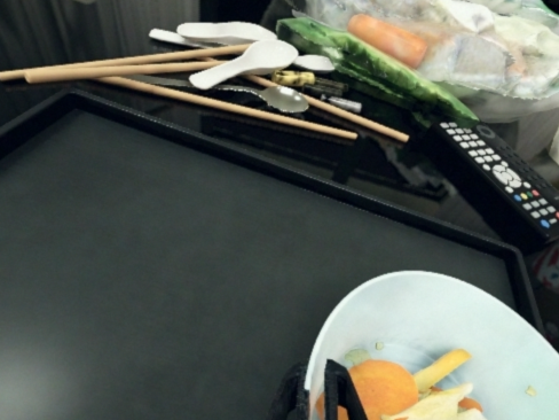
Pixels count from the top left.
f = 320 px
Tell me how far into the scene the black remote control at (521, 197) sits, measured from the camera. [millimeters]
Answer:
The camera is 278 mm from the black remote control at (521, 197).
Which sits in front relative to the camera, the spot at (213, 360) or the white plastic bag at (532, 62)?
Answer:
The spot at (213, 360), I think.
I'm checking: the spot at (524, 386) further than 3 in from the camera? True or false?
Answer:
true
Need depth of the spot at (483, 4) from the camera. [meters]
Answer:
It's about 0.402 m away.
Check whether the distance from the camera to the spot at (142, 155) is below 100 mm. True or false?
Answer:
false
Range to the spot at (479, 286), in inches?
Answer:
Estimated at 8.4 in.
